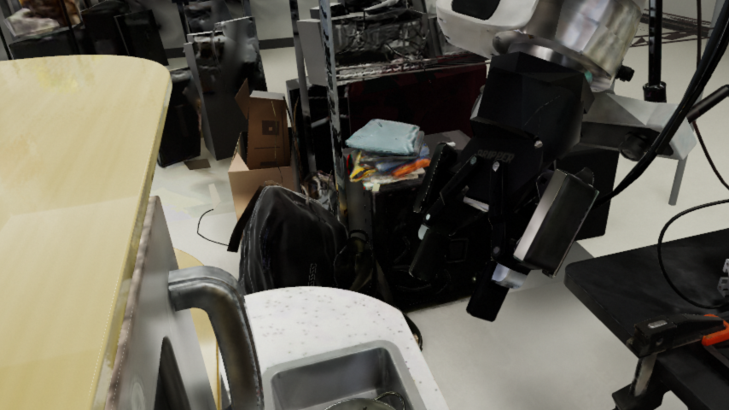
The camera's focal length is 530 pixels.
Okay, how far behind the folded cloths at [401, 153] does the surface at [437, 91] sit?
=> 75 centimetres
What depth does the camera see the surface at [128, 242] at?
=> 20 centimetres
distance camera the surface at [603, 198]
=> 33 centimetres
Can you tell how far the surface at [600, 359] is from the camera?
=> 143 centimetres
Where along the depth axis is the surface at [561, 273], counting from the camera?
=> 177 centimetres
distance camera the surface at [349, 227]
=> 177 centimetres
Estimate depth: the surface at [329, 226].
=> 148 centimetres
